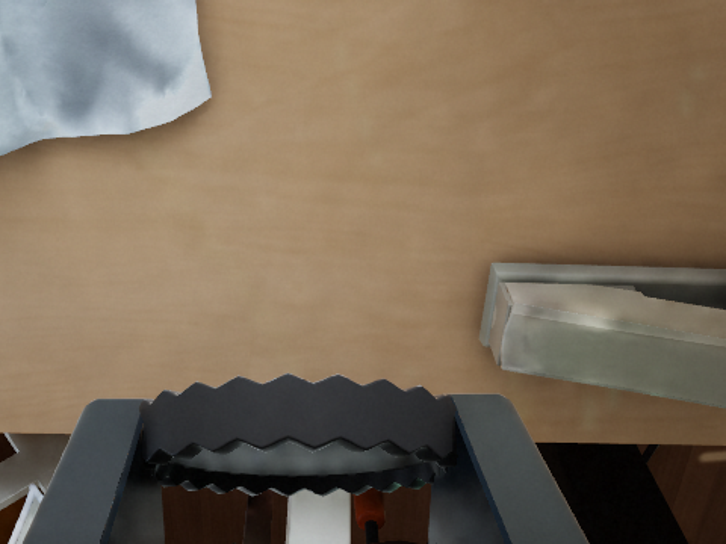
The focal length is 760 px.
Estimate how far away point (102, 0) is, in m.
0.260
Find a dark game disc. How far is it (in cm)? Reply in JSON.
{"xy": [204, 445], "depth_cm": 6.3}
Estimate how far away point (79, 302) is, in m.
0.327
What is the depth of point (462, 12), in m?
0.261
